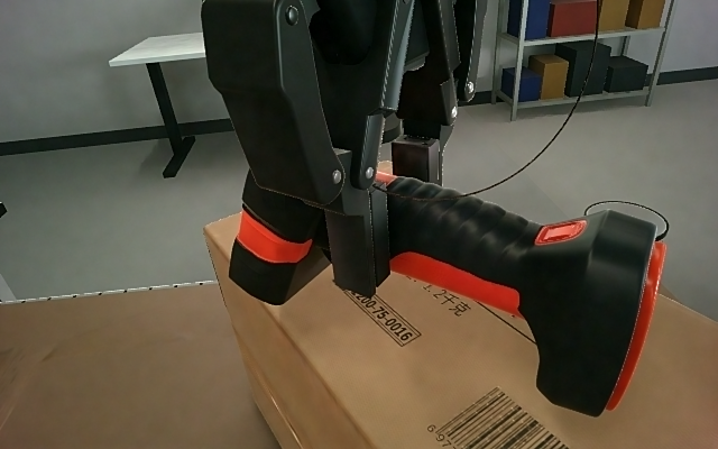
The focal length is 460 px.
> How far off is the spot at (291, 199) from whoever took this picture?
193 millimetres
> How much is the distance from the barcode scanner at pixel (607, 260) to the spot at (305, 385)?
199 millimetres
> What's the depth of the spot at (305, 385) in this frame?
283 millimetres
> The barcode scanner at pixel (607, 260) or the spot at (279, 356), which one's closer?
the barcode scanner at pixel (607, 260)
